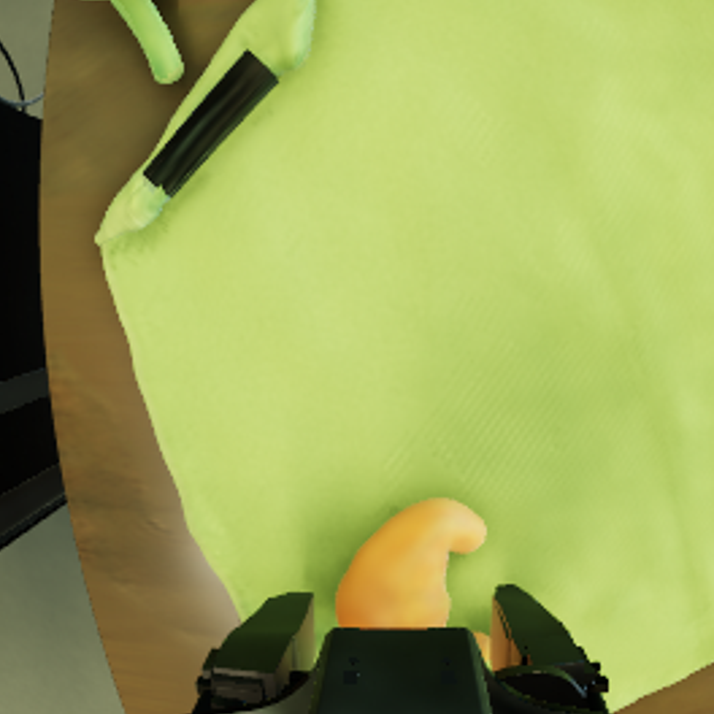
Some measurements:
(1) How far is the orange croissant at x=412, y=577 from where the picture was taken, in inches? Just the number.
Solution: 6.6
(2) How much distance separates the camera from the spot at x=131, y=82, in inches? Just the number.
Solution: 6.9
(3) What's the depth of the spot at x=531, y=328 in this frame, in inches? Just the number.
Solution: 7.0
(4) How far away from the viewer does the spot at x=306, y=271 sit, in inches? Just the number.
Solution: 7.1
